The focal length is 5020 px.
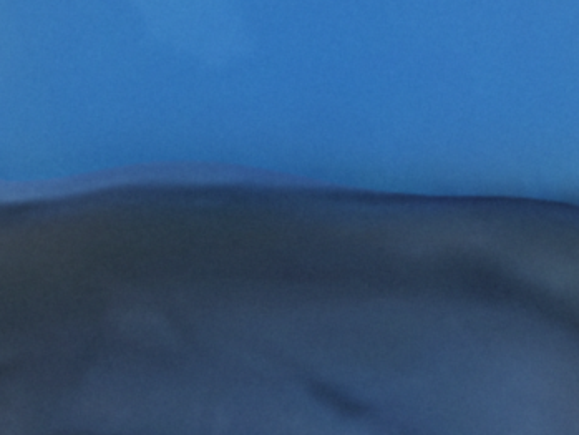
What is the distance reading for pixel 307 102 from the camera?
1.360 meters

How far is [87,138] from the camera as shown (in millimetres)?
1392

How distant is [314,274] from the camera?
4.363 feet

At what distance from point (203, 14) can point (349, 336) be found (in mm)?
113

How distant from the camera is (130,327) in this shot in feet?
4.359

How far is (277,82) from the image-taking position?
136.3 cm

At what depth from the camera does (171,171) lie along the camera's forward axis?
1.376m

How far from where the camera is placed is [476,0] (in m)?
1.338

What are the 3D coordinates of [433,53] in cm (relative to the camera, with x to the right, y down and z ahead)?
(3.9, -4.4, 134.3)

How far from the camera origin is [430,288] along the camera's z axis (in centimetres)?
131.5

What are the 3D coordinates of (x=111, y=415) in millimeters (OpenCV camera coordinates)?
(-46, 52, 1308)

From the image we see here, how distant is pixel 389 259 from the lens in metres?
1.328

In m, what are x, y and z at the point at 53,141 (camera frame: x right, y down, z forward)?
(-0.065, -0.021, 1.397)
